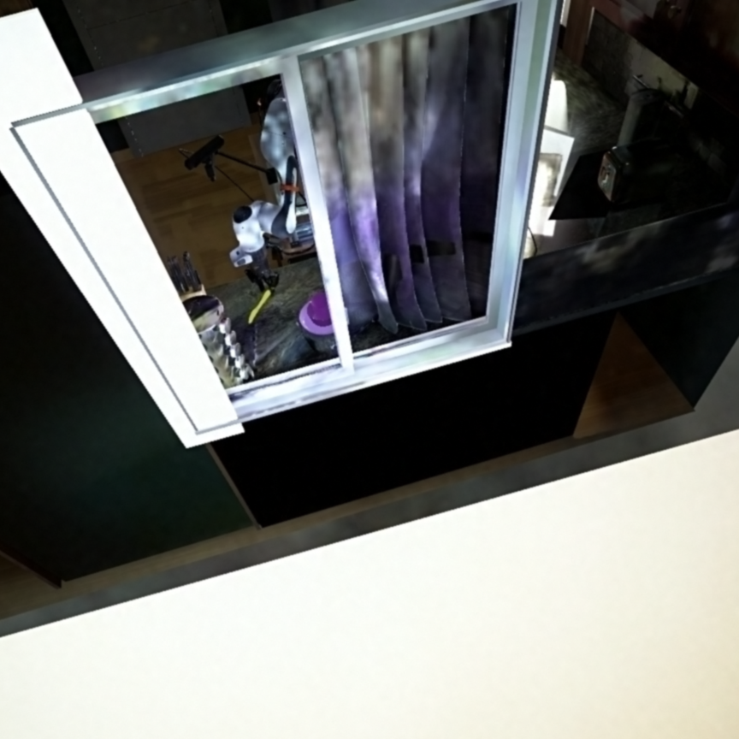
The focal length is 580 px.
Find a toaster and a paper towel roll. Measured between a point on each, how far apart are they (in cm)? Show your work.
Toaster: at (636, 174), depth ≈ 211.2 cm
Paper towel roll: at (639, 109), depth ≈ 211.0 cm
Gap in the image plane ≈ 23.4 cm
Depth gap = 211.2 - 211.0 = 0.2 cm
Straight-line distance = √(gap in the image plane² + depth gap²) = √(23.4² + 0.2²) = 23.4 cm
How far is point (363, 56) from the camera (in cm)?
124.3
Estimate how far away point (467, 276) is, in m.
1.859
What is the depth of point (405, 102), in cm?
137.3
